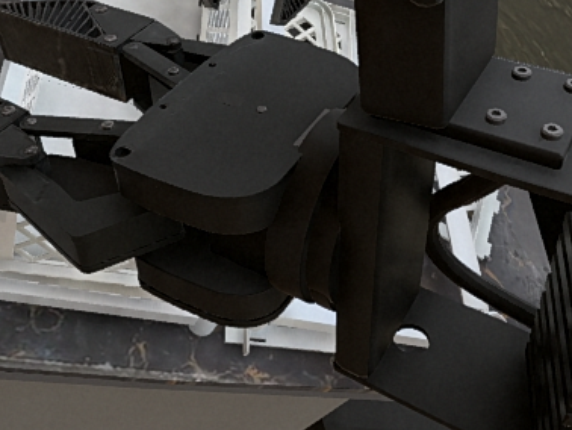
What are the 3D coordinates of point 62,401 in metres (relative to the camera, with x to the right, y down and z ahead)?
(-0.215, 0.178, 0.679)

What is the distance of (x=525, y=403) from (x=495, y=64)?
0.101 metres

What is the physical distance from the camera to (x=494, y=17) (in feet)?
0.510

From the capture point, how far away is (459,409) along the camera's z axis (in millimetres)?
210

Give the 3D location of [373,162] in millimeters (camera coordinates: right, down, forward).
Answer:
(19, -12, 157)

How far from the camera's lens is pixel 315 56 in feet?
0.698

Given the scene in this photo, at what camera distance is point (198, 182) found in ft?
0.569

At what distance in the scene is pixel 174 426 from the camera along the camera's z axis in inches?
33.02

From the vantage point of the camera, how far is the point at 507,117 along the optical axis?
14.8 cm

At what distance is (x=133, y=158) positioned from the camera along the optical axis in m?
0.180

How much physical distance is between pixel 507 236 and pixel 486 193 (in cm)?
50.5

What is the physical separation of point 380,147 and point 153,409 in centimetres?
66.1

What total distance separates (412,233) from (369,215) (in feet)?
0.118

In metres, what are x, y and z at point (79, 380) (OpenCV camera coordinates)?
(-0.153, 0.121, 0.521)

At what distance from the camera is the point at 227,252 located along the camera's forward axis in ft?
0.668

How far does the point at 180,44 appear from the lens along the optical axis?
0.249 meters

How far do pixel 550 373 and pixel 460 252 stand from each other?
0.392 m
